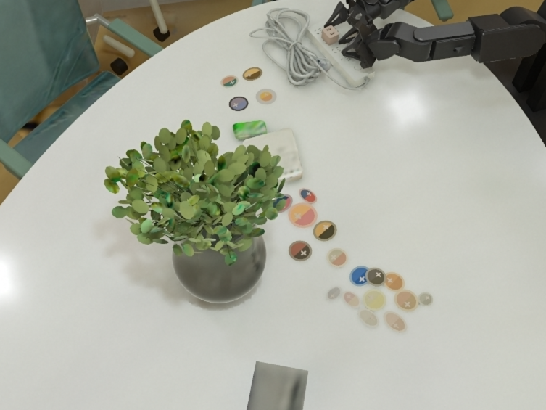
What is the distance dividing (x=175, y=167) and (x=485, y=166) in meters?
0.825

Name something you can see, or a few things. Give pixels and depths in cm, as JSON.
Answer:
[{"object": "grey cable coil", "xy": [294, 51], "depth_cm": 196.5}, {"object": "round token", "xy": [373, 322], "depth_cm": 159.3}, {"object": "small green block", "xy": [241, 131], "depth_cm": 183.9}]

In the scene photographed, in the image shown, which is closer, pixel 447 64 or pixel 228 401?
pixel 228 401

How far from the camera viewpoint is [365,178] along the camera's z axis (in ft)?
5.890

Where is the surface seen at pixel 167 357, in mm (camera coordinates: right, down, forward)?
(-223, 320, 1543)

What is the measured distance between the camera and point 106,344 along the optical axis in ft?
5.101

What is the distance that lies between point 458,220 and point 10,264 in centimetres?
103.8

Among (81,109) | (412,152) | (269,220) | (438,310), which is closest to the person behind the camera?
(438,310)

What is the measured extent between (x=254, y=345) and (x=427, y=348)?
0.369 metres

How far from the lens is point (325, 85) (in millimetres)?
1951

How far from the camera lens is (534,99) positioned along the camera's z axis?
8.230 ft

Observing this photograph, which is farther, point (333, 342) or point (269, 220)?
point (269, 220)

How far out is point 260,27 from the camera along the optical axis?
2.057m

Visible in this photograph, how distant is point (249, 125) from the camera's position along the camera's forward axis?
185.1cm

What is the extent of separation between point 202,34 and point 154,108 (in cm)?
28.8

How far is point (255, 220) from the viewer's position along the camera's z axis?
1.352 meters

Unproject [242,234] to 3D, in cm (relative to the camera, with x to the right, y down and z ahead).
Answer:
(-5.8, 5.6, 139.2)

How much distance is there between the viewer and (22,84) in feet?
7.102
